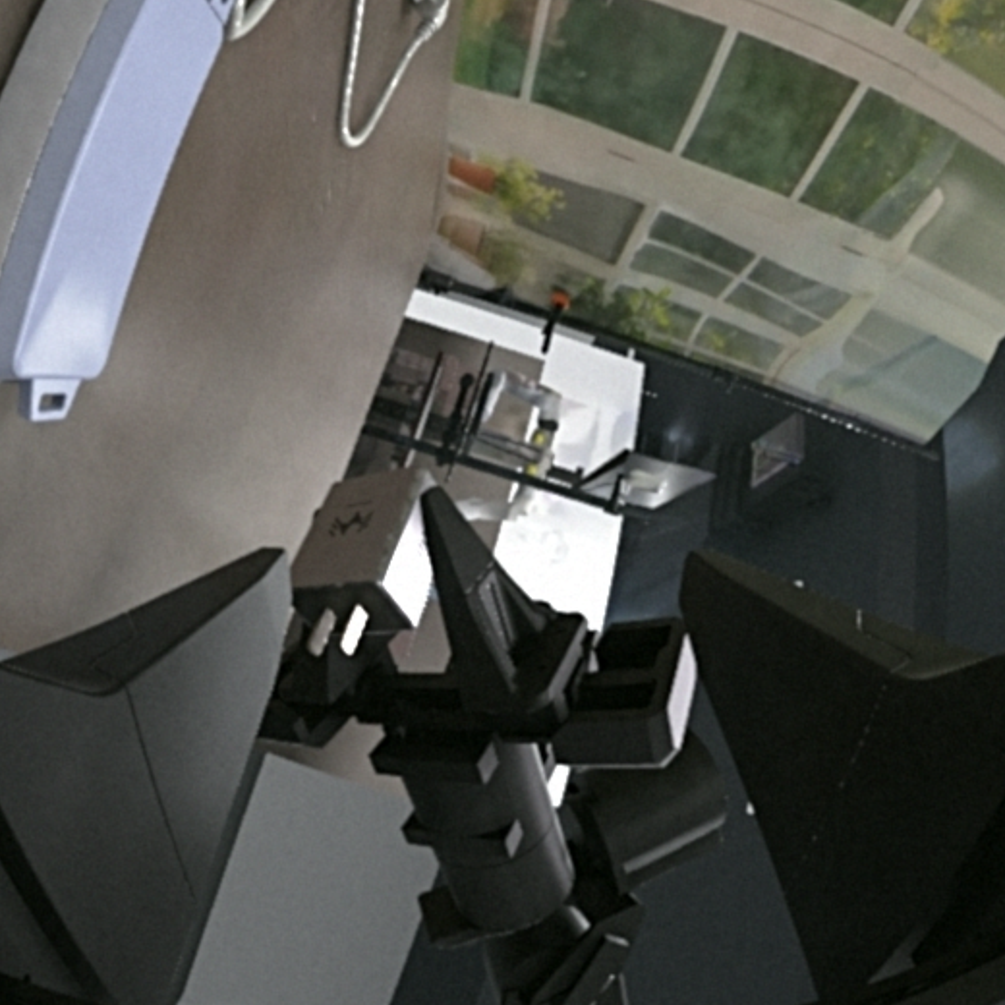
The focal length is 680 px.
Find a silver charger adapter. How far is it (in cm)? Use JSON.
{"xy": [346, 571], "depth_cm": 20.5}
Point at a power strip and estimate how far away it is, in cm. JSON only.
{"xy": [105, 169], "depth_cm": 13.8}
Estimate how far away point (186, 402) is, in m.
0.32
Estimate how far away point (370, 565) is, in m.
0.20
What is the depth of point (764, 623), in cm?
7.8
